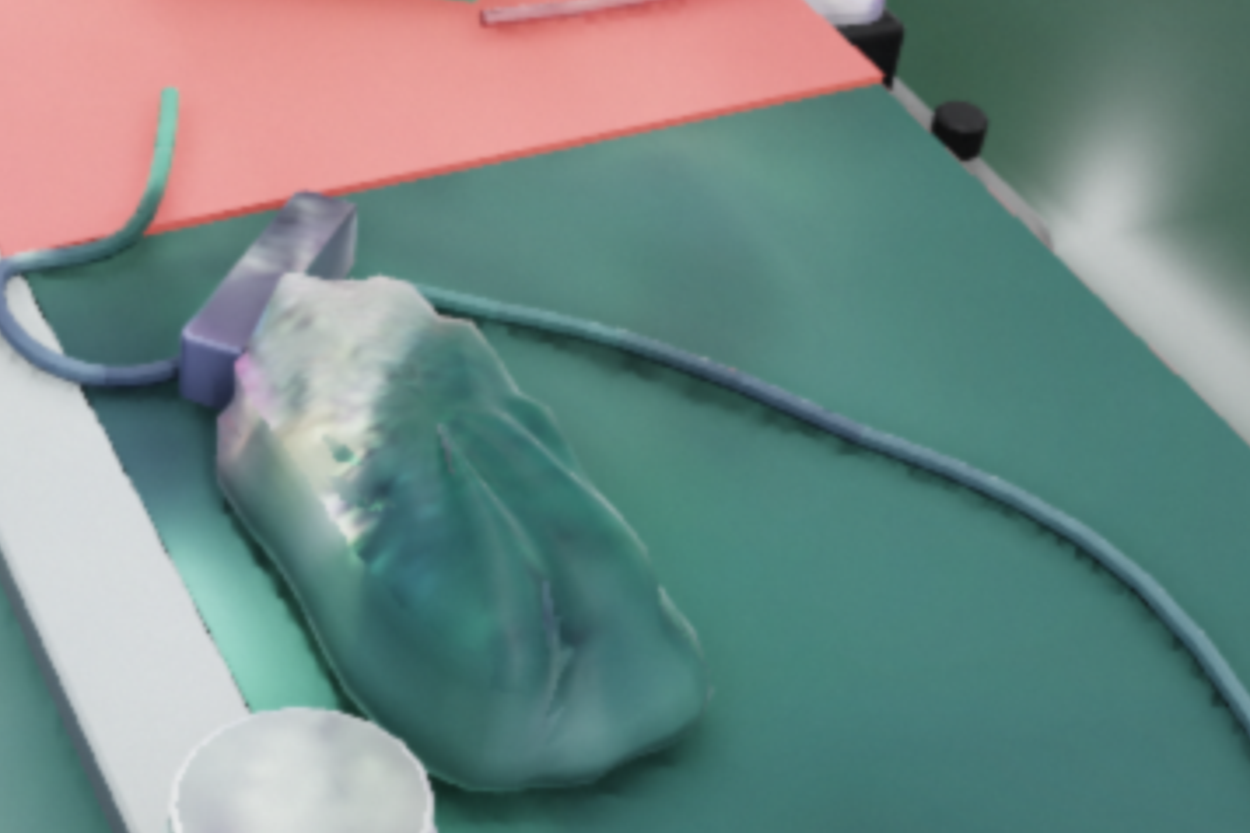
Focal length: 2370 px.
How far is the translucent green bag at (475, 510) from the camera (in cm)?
57.2
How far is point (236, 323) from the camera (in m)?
0.615
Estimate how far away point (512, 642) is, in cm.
50.8
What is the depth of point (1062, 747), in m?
0.569
